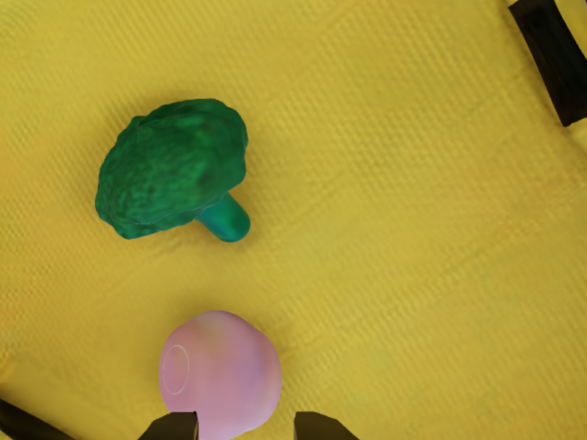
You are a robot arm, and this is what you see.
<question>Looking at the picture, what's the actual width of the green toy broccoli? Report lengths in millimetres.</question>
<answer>46 mm</answer>
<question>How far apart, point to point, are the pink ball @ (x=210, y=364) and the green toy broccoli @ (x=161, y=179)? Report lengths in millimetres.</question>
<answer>60 mm</answer>
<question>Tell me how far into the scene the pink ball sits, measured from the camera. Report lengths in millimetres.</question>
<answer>221 mm</answer>
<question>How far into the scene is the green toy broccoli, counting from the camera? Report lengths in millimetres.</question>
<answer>209 mm</answer>
